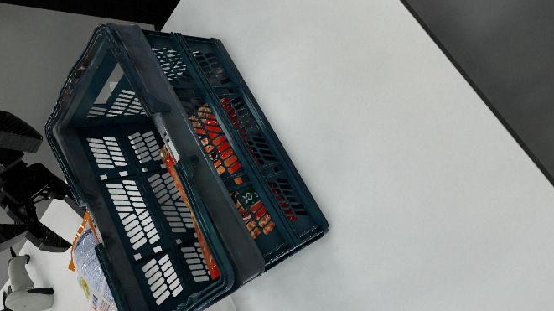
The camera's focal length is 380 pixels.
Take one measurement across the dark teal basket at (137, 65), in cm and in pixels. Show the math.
Real size ≈ 25.4 cm
Edge pixels: (81, 208), (258, 104)
Size in pixels = sqrt((258 - 81)^2 + (208 - 104)^2) = 205 px
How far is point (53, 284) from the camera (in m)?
0.938
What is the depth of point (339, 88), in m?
0.420
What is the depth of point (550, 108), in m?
0.918
